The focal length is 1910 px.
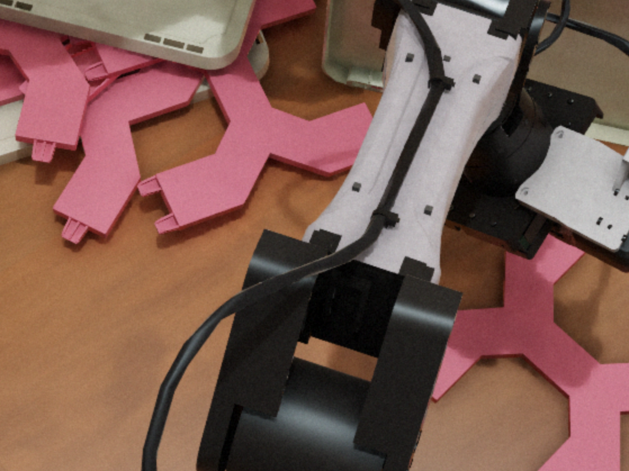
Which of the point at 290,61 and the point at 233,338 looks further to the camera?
the point at 290,61

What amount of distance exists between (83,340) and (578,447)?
1.109 ft

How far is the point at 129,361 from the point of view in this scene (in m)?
1.286

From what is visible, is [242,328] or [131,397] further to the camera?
[131,397]

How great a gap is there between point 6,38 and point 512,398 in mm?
427

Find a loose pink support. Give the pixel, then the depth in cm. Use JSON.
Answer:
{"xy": [308, 150], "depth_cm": 133.2}

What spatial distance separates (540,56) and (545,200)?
248 mm

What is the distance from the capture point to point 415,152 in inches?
34.02

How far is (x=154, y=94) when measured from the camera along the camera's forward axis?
1340 mm

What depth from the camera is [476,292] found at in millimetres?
1315

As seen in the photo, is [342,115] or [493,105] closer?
[493,105]

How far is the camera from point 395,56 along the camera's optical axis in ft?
3.017

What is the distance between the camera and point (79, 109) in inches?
51.45

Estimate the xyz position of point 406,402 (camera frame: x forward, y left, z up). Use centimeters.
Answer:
(81.7, -3.9, -7.1)

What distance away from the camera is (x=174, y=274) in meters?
1.312

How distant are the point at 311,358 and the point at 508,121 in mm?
291

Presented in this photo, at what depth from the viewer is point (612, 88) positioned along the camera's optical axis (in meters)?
1.312

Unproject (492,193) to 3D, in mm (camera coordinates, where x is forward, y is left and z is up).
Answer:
(1099, -103, 24)
